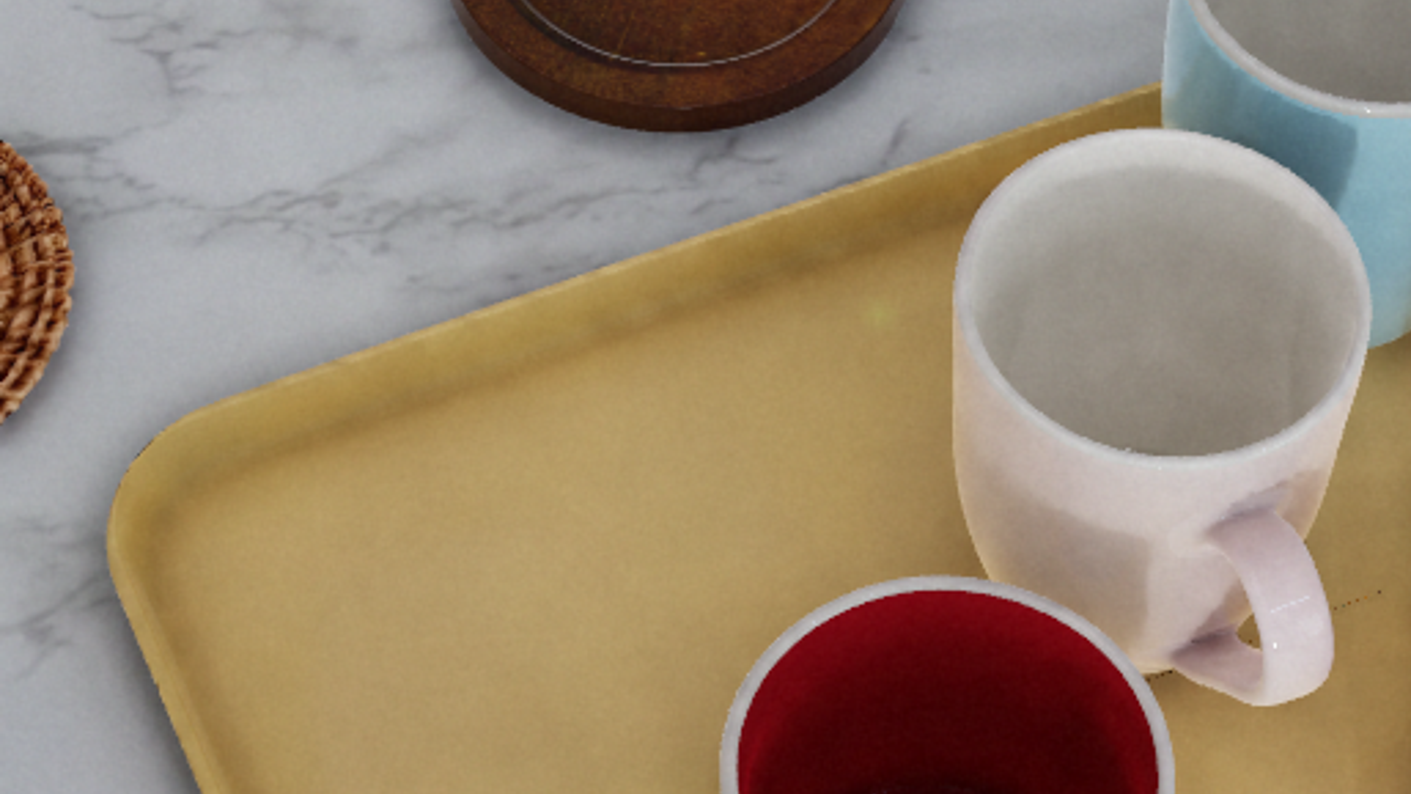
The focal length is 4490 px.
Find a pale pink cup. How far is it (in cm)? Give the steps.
Location: (1099, 306)
Opposite edges: (952, 387), (1342, 431)
Size in pixels = √((1342 - 952)² + (431 - 387)²) = 392 px
Actual size ≈ 7.6 cm
Distance from the camera = focal length × actual size / size in pixels = 4490 × 7.6 / 392 = 87.1 cm
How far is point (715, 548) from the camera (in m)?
0.954
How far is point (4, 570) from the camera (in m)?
0.945
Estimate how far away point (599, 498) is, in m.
0.959
